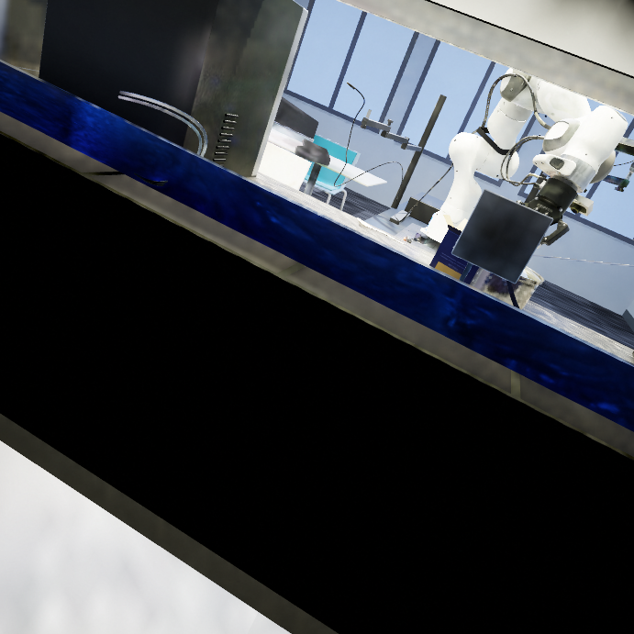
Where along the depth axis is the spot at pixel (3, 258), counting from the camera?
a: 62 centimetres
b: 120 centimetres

b

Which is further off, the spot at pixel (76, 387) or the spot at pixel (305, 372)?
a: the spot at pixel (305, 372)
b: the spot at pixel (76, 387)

b

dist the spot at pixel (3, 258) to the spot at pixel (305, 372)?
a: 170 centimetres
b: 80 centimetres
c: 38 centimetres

b

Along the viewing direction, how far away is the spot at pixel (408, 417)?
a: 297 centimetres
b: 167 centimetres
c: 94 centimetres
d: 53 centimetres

c

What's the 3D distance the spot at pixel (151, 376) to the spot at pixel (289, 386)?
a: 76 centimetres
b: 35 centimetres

b

